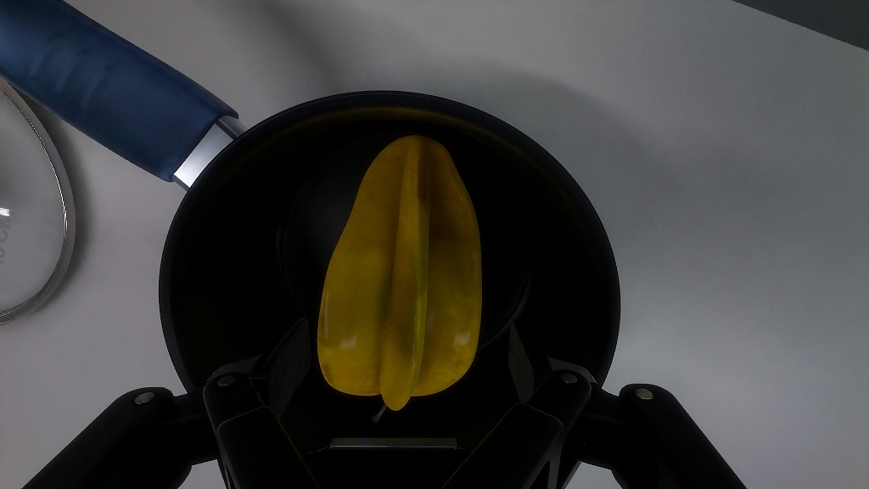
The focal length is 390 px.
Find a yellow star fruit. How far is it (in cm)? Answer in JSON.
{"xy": [412, 291], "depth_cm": 15.6}
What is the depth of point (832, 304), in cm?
23.9
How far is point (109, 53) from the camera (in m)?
0.117
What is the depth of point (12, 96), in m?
0.196
